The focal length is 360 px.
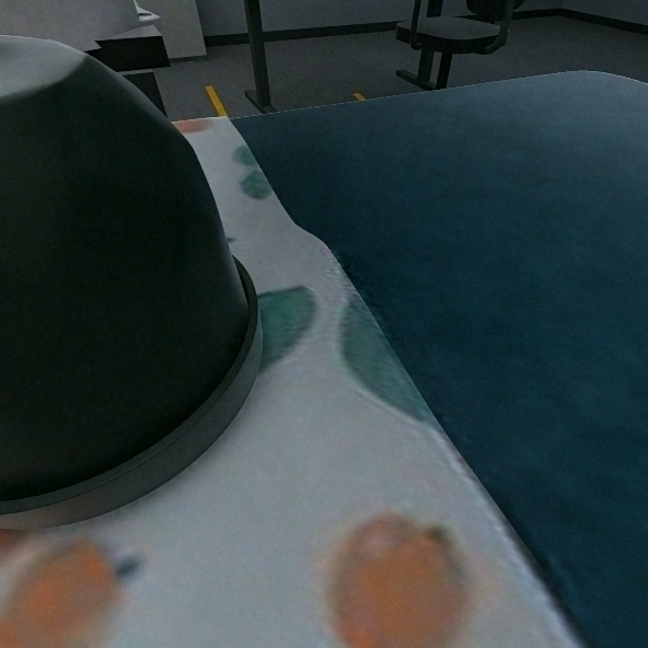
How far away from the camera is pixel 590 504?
0.263ft

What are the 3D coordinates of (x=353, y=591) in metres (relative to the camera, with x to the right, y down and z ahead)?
(0.006, 0.050, 0.072)

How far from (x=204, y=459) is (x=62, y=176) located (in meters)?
0.07

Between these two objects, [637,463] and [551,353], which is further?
[551,353]

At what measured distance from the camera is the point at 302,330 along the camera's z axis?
0.370 feet

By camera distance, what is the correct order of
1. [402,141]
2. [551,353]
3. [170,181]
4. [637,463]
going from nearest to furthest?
1. [170,181]
2. [637,463]
3. [551,353]
4. [402,141]

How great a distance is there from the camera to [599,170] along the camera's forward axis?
0.18 meters

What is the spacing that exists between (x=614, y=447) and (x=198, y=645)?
99 mm

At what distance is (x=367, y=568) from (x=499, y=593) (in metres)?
0.03

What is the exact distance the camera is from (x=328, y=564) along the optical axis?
75mm

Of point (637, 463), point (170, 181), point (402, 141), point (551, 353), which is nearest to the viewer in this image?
point (170, 181)

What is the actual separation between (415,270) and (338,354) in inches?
1.85

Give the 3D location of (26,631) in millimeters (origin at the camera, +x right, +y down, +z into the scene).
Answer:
(-52, 54, 71)

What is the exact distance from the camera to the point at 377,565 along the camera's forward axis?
7.5 cm

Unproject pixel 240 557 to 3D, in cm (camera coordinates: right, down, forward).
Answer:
(-1.6, 4.6, 7.7)

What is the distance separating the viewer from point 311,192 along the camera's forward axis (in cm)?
16.6

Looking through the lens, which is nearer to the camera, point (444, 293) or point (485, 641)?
point (485, 641)

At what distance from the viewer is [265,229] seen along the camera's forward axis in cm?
14.7

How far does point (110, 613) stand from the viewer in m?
0.07

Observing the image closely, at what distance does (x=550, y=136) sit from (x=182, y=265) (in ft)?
0.78

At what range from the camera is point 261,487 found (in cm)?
8.5

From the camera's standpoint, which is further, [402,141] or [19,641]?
[402,141]

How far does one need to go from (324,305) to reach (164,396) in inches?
2.32
